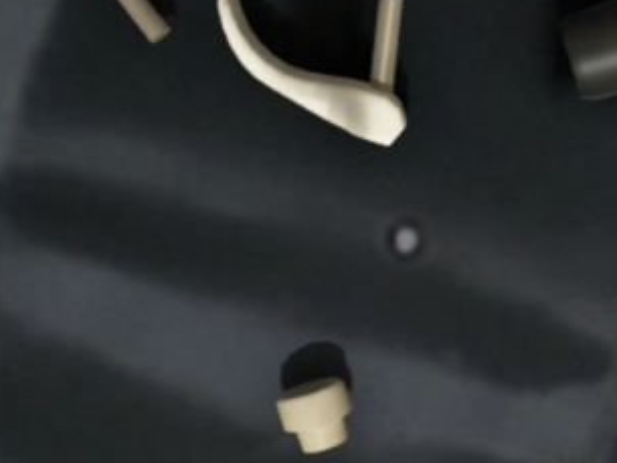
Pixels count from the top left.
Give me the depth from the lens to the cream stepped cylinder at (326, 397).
Its depth is about 24.9 cm.
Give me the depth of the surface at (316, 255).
Its depth is about 25.7 cm.
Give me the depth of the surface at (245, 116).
Its depth is about 25.5 cm.
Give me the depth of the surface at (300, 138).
Its depth is about 25.5 cm.
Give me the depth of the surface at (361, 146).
Its depth is about 25.4 cm.
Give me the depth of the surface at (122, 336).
Its depth is about 26.1 cm.
